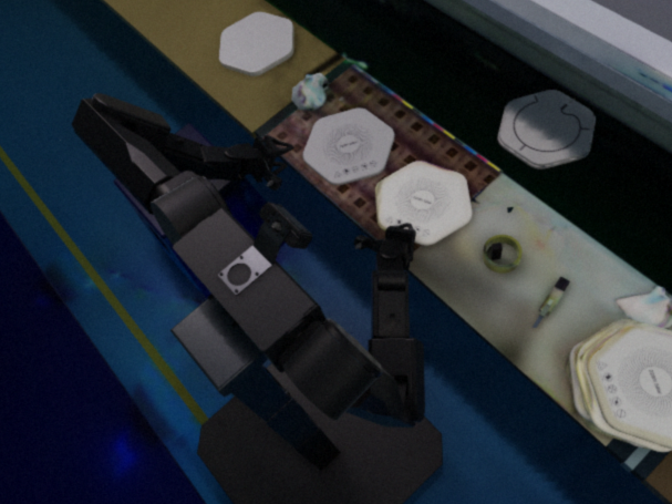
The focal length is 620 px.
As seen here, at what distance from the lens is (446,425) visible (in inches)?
83.82

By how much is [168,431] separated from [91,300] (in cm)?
68.7

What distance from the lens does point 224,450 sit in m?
1.96

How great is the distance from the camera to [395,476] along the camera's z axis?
184.1 centimetres

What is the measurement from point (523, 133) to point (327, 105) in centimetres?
56.3

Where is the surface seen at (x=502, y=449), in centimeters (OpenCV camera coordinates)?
(55.3, 65.6, 206.7)

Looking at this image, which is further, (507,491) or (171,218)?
(507,491)

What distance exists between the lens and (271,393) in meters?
1.23

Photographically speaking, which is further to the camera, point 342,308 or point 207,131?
point 207,131

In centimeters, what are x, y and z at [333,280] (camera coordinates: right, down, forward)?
(-0.9, 11.4, 244.9)

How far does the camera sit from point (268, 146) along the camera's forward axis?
156.0 cm

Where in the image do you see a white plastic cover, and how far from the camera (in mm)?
[422, 185], 1625 mm

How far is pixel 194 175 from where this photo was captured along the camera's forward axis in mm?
1157

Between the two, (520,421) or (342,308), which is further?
(342,308)

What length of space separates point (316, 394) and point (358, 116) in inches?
41.49

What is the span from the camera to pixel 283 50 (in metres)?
1.92

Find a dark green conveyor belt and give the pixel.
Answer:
(422, 61)

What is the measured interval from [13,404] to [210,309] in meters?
1.70

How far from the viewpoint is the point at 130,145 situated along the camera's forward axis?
3.924 feet
